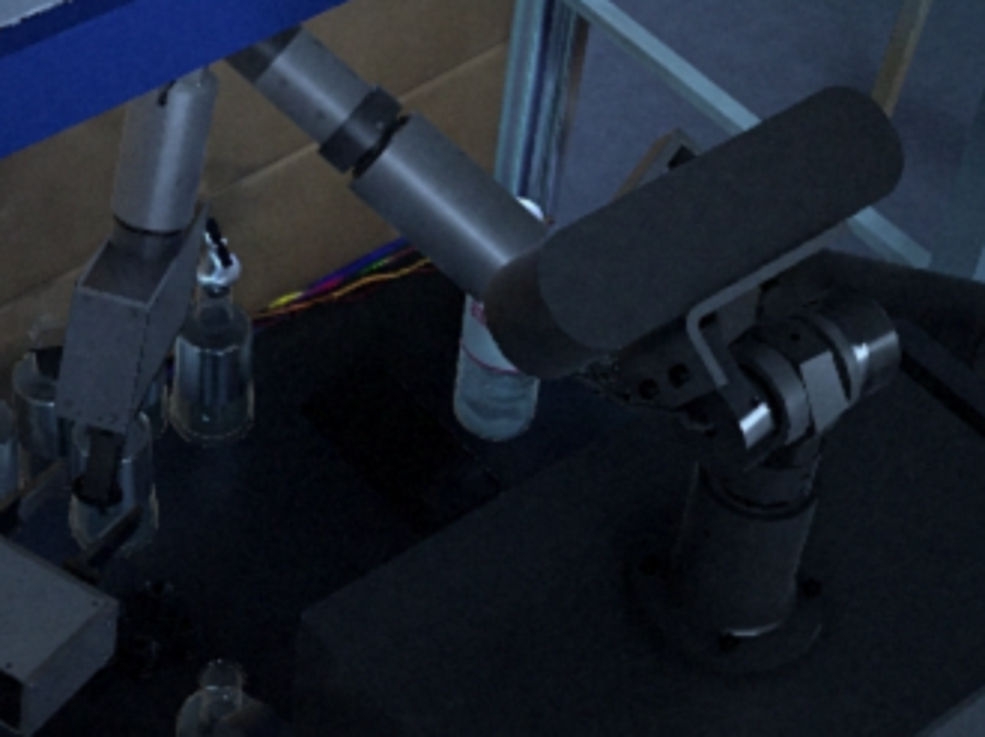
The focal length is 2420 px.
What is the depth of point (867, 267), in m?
1.31
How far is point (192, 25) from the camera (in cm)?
96.2
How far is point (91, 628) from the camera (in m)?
1.36
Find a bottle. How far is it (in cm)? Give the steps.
Location: (204, 377)
Opposite edges: (173, 367), (249, 367)
Size in pixels = 249 - 173 = 76 px
True size: about 5.6 cm
Distance from the camera = focal length * true size / size in pixels = 2420 * 5.6 / 76 = 178.3 cm
